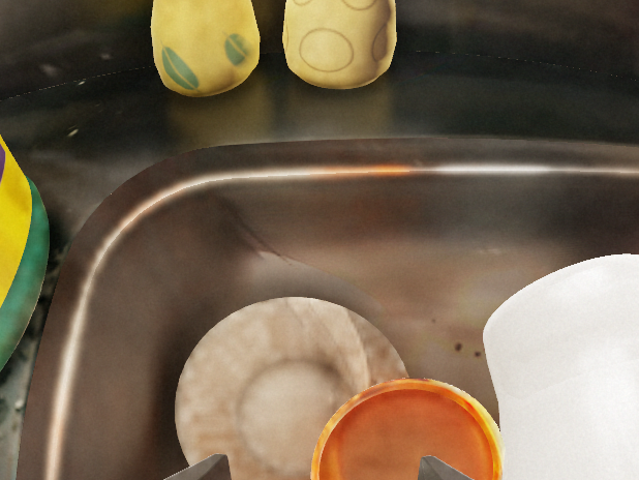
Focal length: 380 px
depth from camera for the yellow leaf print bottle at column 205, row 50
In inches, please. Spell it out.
six inches
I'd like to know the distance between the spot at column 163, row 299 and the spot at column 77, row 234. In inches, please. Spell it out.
three inches
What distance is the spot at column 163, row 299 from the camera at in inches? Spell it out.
eight inches
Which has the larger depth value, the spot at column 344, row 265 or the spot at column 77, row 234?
the spot at column 344, row 265
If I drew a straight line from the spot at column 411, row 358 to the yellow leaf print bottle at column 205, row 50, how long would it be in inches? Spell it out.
nine inches
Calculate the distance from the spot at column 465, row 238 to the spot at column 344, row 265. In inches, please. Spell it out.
three inches
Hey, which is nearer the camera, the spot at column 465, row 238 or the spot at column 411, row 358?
the spot at column 465, row 238
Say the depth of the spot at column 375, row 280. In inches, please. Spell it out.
ten inches
